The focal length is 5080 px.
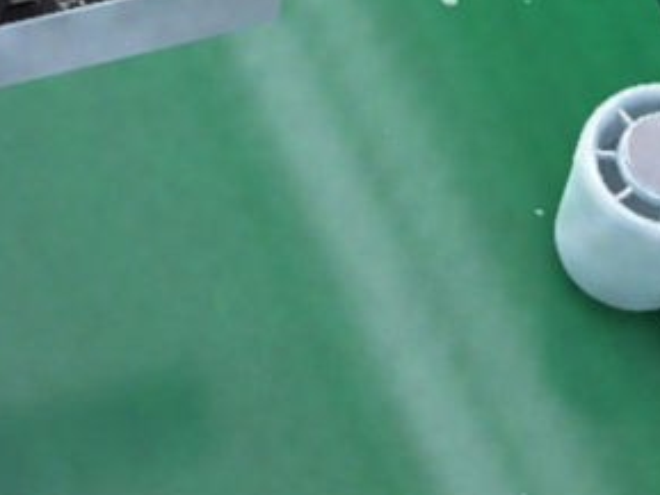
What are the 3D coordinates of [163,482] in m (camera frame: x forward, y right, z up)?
(1.621, -0.053, -0.075)

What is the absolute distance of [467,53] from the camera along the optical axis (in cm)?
172.7

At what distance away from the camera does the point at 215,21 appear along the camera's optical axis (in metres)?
1.566

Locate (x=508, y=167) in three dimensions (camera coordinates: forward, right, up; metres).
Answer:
(1.703, 0.060, 0.027)

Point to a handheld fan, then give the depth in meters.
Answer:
(624, 208), 1.623 meters

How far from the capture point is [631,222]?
1.622m

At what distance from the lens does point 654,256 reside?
1636 mm

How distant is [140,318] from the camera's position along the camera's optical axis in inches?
65.14

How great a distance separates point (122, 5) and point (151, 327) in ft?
0.494

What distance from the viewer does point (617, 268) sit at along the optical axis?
64.90 inches

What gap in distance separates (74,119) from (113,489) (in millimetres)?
144

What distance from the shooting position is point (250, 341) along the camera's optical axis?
165.4 cm

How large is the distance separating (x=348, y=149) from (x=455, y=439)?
0.117 m

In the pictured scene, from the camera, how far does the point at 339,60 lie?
1.720 metres

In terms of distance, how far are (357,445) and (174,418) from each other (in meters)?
0.060
